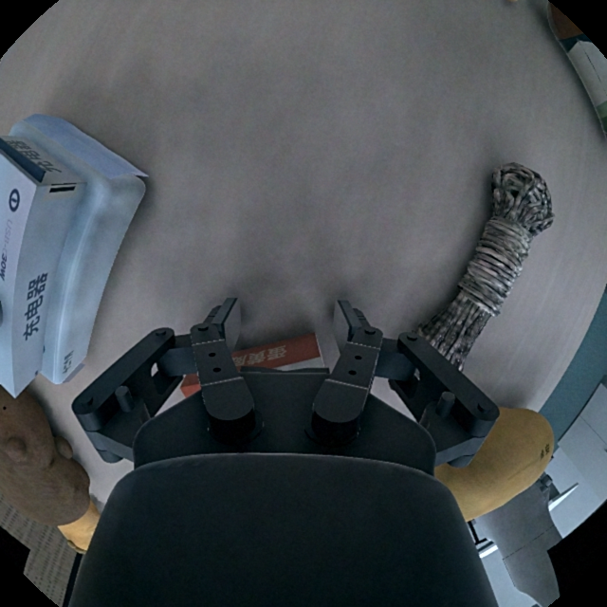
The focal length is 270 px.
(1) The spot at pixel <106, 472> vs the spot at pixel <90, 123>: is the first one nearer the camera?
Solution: no
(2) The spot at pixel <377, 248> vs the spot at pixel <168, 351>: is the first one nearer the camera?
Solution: no
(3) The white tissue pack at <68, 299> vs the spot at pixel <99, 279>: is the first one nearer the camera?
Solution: yes
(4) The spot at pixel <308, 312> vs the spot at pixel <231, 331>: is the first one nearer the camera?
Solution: no
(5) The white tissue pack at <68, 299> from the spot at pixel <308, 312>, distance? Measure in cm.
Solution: 13.9cm
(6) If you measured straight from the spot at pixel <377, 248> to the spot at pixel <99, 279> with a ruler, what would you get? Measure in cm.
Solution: 16.6cm
